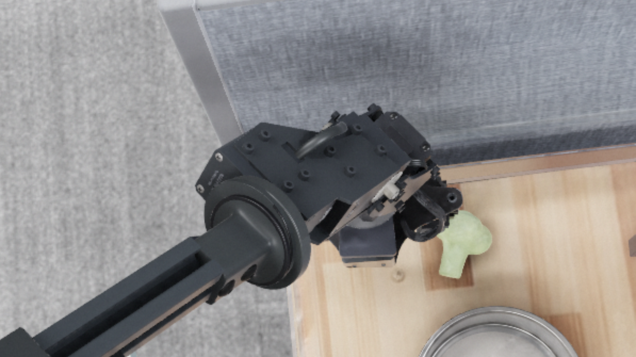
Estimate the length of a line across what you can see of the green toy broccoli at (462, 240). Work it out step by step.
True span ≈ 3.5 cm
Opposite edges: (441, 263), (481, 221)
Span in the image = √((481 - 441)² + (263 - 221)²) = 58 px
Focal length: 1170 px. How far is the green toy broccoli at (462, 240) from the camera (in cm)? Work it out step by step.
Depth = focal length × true span / span in the image = 1170 × 3.5 / 58 = 70.6 cm
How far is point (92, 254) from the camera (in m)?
1.392
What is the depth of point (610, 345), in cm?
70.5
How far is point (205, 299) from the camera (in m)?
0.462
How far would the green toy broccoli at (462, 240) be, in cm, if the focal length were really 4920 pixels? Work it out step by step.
Depth = focal length × true span / span in the image = 4920 × 3.5 / 58 = 296.9 cm
